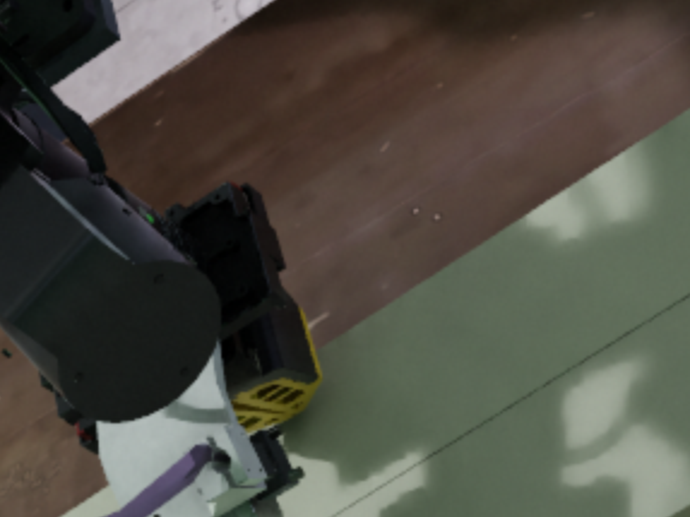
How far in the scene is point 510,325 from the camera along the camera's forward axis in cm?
76.1

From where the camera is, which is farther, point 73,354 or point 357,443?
point 357,443

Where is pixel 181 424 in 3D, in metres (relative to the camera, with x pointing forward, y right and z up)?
(0.692, -0.057, -0.057)

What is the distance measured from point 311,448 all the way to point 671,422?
15.6 centimetres

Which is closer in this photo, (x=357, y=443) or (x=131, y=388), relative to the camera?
(x=131, y=388)

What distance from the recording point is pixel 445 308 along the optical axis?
0.783 meters

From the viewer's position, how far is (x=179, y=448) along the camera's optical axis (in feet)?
2.270

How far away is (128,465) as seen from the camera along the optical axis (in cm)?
69.9

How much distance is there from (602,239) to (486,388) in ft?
0.235

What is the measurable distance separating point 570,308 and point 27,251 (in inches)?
9.45

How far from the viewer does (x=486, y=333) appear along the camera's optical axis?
0.765 metres

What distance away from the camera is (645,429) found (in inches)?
27.72

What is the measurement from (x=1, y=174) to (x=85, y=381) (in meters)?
0.069

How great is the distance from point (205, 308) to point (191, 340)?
0.011 metres

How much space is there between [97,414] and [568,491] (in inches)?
7.36

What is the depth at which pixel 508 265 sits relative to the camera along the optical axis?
0.776m

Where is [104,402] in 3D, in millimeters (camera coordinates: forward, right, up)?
(611, -73, -44)

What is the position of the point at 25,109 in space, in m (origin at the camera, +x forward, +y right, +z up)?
(1.131, -0.181, 0.084)

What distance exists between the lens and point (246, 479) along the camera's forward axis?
25.80 inches

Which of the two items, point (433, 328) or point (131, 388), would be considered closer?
point (131, 388)

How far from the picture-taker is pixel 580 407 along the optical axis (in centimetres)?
72.4
